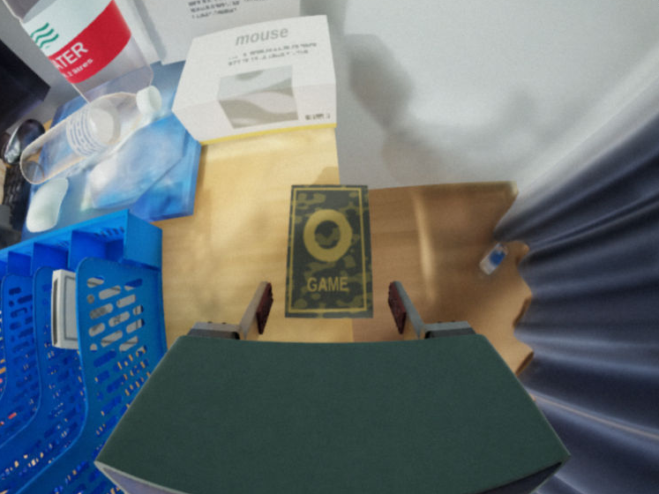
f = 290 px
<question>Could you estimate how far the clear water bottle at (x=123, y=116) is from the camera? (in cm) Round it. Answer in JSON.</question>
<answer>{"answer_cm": 22}</answer>
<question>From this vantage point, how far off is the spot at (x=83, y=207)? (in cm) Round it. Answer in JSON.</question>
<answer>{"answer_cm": 25}</answer>
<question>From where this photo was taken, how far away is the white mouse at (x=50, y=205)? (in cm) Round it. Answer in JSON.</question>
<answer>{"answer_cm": 21}</answer>
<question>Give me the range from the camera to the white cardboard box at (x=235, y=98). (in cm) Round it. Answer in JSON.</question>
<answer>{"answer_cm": 21}</answer>
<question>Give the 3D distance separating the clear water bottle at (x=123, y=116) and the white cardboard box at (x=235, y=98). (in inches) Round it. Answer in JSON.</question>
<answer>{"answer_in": 5}</answer>
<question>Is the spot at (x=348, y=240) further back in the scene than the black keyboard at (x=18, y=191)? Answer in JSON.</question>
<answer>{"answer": false}</answer>
